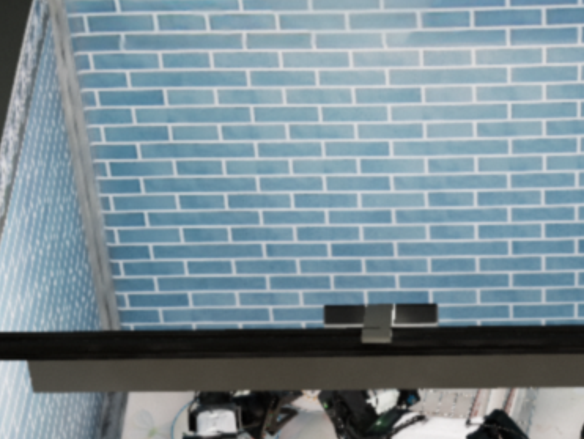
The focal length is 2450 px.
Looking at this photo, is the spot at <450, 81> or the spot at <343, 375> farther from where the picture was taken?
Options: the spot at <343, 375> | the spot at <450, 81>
the spot at <450, 81>
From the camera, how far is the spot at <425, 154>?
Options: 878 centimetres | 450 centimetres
450 centimetres
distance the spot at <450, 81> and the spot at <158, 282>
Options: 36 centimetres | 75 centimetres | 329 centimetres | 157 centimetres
75 centimetres
